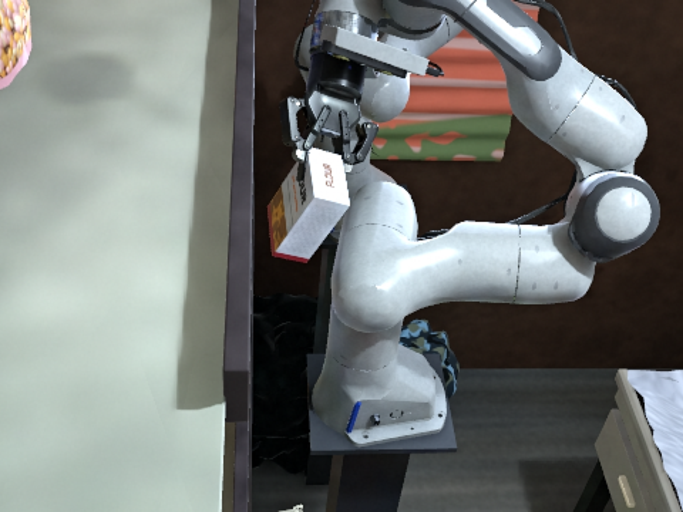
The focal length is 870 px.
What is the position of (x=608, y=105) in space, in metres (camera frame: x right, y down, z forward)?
(0.349, -0.196, 1.130)

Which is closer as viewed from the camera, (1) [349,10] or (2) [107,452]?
(2) [107,452]

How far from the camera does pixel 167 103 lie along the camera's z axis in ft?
1.863

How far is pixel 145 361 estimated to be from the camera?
41.2 cm

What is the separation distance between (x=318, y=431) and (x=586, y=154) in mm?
608

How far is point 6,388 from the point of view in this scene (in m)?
0.395

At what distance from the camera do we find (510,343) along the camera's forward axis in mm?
2667

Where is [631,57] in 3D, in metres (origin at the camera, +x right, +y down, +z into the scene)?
(0.668, -0.458, 1.992)

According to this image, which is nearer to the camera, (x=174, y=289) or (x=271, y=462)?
(x=174, y=289)

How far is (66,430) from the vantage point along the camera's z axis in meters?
0.381

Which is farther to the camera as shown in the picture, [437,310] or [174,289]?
[437,310]

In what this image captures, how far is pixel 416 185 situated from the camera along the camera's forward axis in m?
2.214

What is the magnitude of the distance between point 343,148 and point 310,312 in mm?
1295

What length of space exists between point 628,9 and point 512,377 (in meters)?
1.244

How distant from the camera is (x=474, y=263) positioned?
1158 mm

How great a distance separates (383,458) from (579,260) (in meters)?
0.532

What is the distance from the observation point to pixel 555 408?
2.650m
